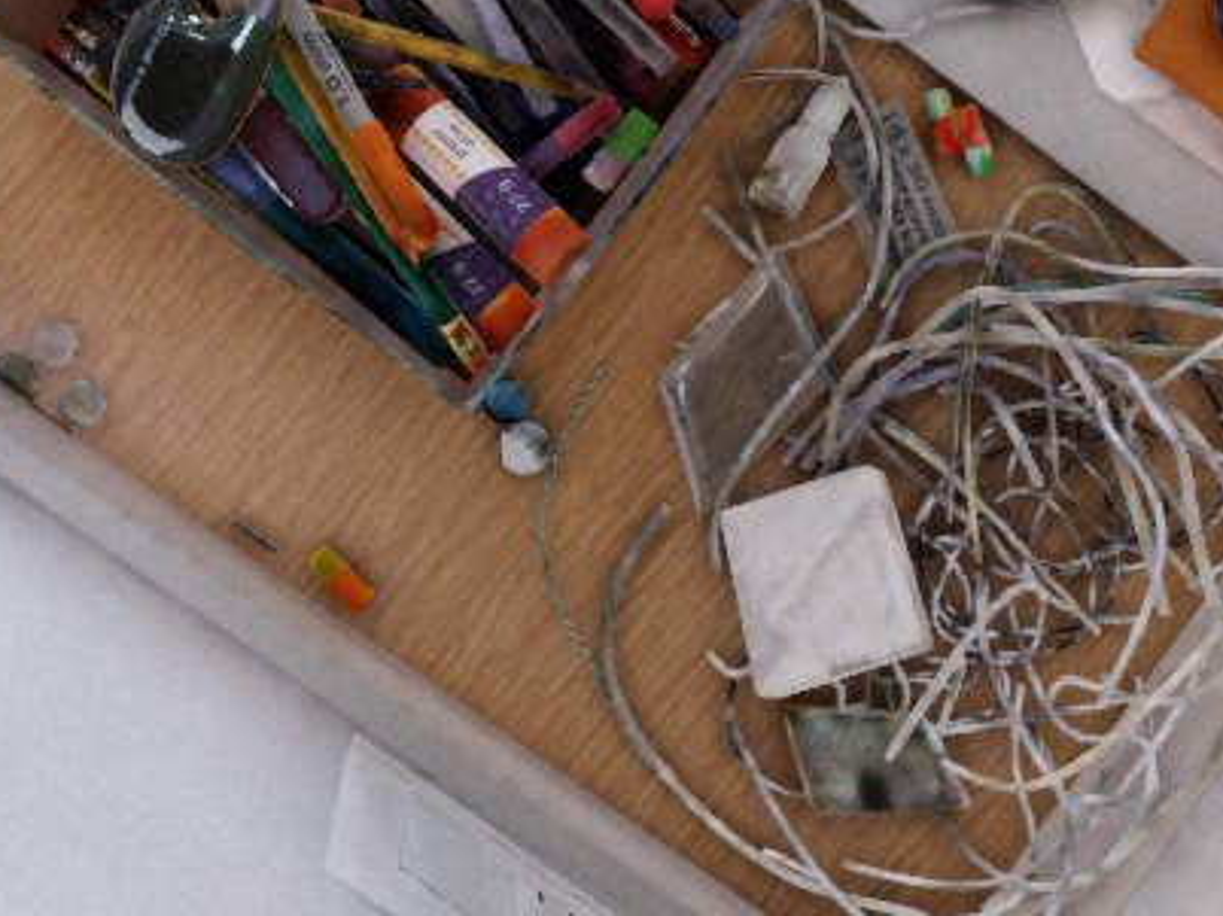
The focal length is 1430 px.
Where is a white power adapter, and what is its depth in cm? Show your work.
Pixel: (838, 564)
Endpoints: (792, 487), (847, 675)
Span in pixels = √((847 - 792)² + (675 - 487)²) = 196 px
Real span ≈ 7.6 cm
Distance = focal length · real span / span in pixels = 1430 · 7.6 / 196 = 55.4 cm
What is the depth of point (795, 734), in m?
0.588
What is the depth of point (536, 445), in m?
0.594
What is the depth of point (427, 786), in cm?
51.7
